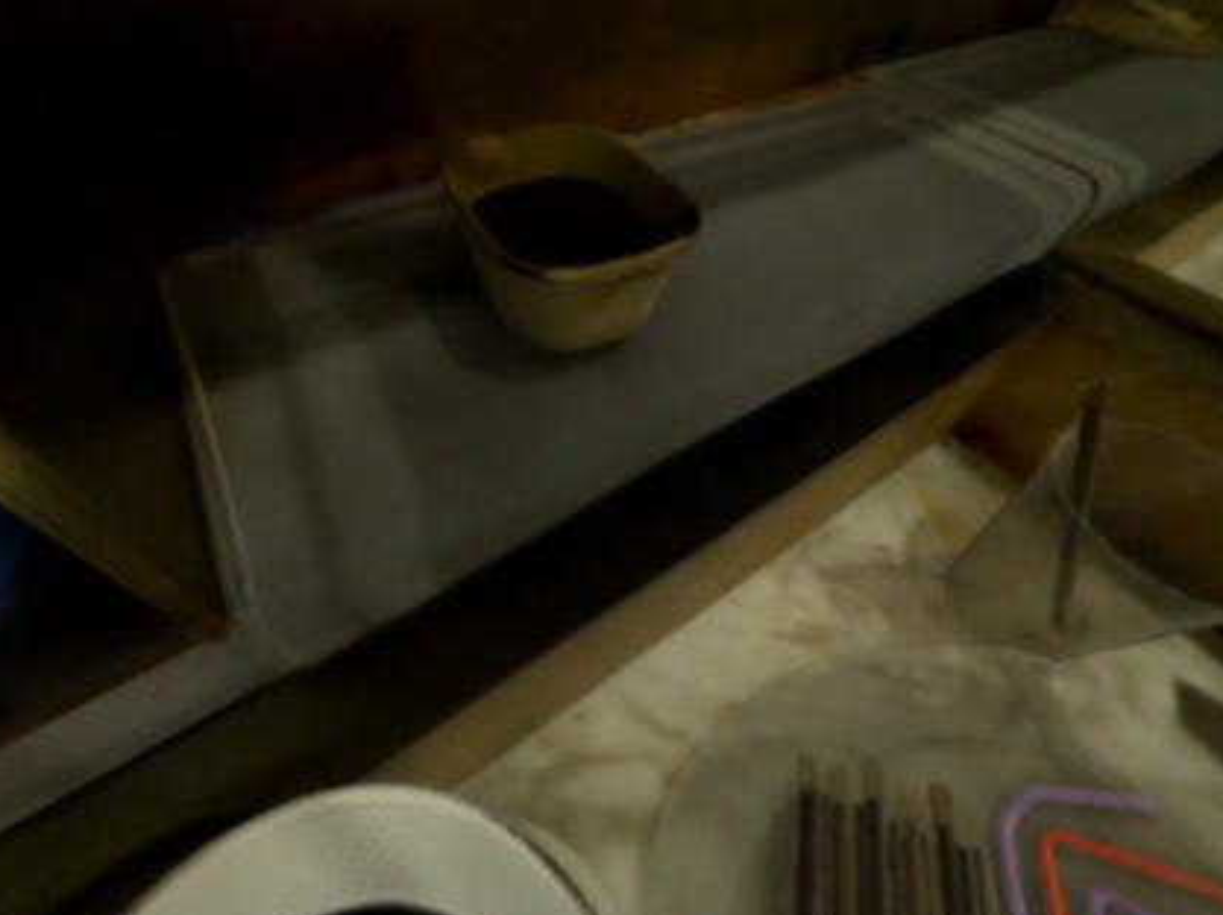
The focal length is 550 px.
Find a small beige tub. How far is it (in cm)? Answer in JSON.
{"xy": [544, 200], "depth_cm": 21.5}
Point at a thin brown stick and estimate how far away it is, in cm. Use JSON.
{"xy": [1101, 394], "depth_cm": 19.4}
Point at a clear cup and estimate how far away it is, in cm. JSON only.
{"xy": [1177, 552], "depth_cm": 26.7}
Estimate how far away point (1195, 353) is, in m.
0.297
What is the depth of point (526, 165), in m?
0.219
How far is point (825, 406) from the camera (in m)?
0.264
